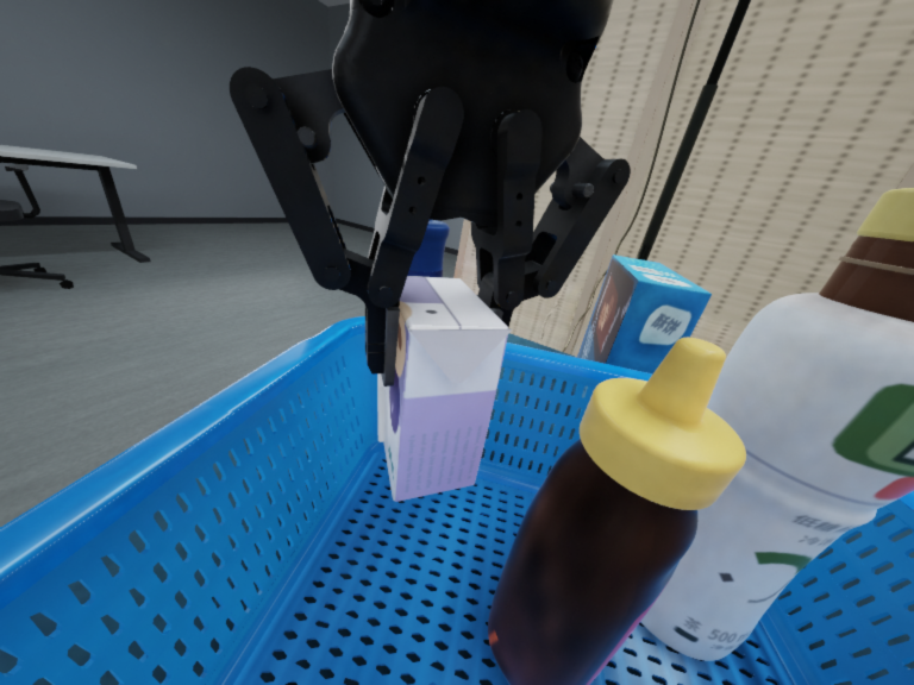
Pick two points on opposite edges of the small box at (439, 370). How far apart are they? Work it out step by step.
Physical span ≈ 10.8 cm
Endpoints: (409, 499), (461, 279)
Apparent span = √((461 - 409)² + (499 - 279)²) = 226 px
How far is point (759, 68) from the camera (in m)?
0.631
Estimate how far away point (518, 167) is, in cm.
10.1
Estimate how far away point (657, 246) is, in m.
0.813
